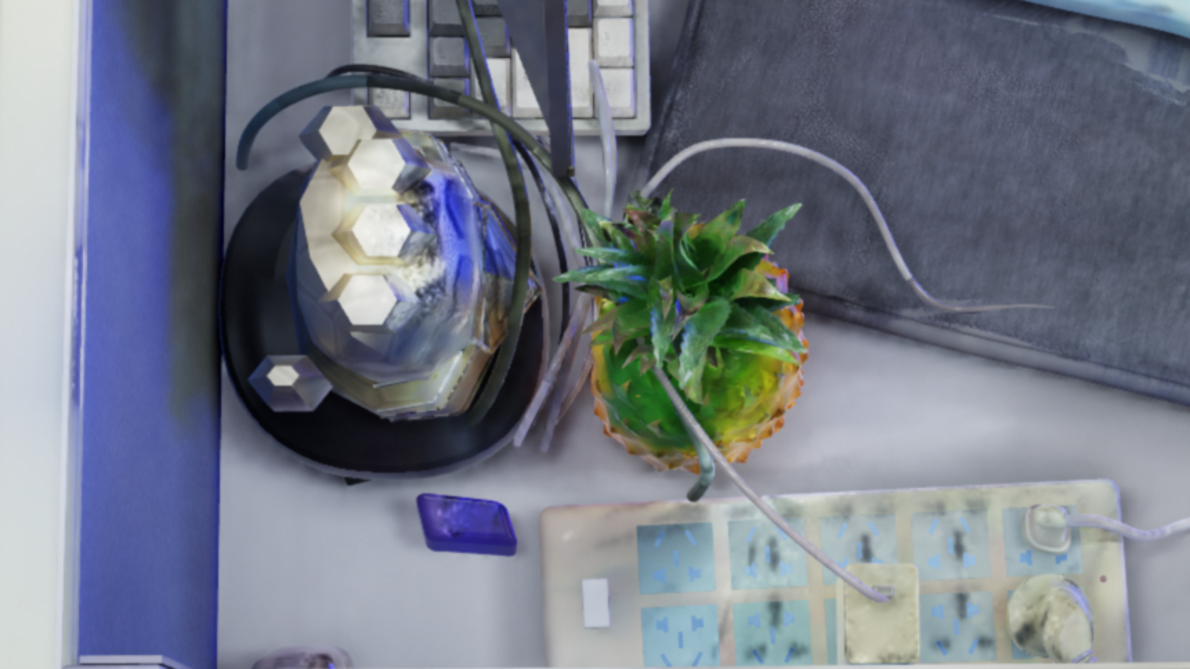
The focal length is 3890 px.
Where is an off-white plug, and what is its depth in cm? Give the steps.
Location: (1049, 614)
Edges: (1006, 618), (1094, 618)
Size in pixels = 1094 - 1006 = 88 px
Actual size ≈ 3.9 cm
Depth = focal length · actual size / size in pixels = 3890 · 3.9 / 88 = 172.4 cm
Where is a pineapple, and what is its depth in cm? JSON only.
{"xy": [657, 275], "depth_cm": 160.7}
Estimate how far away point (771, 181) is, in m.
1.776
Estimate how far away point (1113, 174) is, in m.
1.779
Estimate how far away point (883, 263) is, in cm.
177.1
